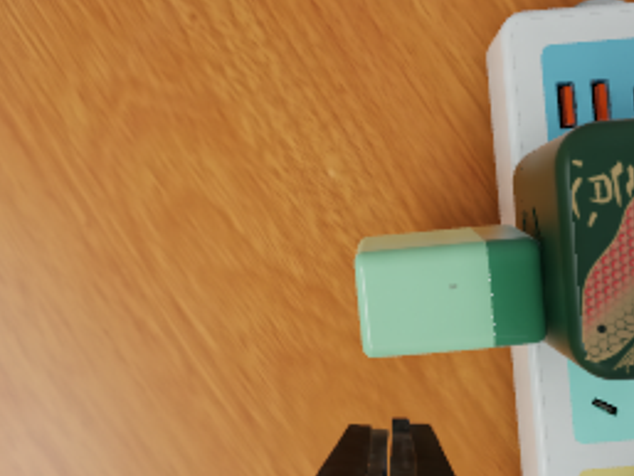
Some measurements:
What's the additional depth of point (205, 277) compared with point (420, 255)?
About 0.07 meters

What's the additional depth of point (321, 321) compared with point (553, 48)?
About 0.03 meters

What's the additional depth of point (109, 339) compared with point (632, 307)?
About 0.10 meters

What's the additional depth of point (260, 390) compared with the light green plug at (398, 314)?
About 0.07 meters

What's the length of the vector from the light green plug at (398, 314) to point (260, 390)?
About 0.09 meters

